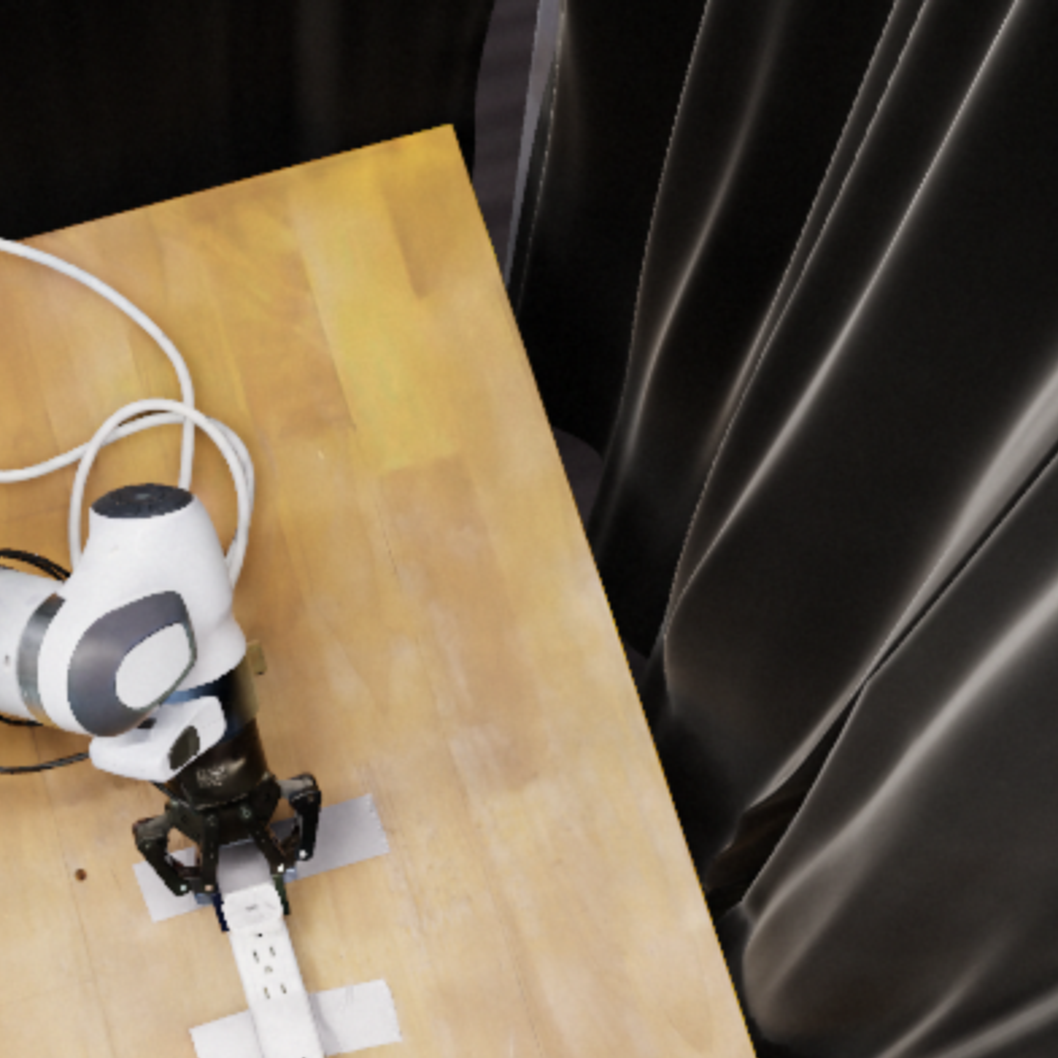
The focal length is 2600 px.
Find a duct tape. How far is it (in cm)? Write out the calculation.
Location: (341, 1013)
Endpoints: (197, 1054), (393, 1005)
Size in the image = √((393 - 197)² + (1054 - 1005)²) = 202 px
Actual size ≈ 15.1 cm
Distance from the camera = focal length · actual size / size in the image = 2600 · 15.1 / 202 = 194.4 cm
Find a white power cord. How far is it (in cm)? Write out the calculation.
Location: (225, 438)
Endpoints: (35, 477), (163, 332)
Size in the image = √((163 - 35)² + (477 - 332)²) = 193 px
Actual size ≈ 15.6 cm
Distance from the camera = focal length · actual size / size in the image = 2600 · 15.6 / 193 = 210.2 cm
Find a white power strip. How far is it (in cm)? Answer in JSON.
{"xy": [273, 954], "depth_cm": 193.1}
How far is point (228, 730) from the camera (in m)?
1.789
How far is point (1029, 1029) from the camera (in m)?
1.469
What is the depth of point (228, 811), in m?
1.856
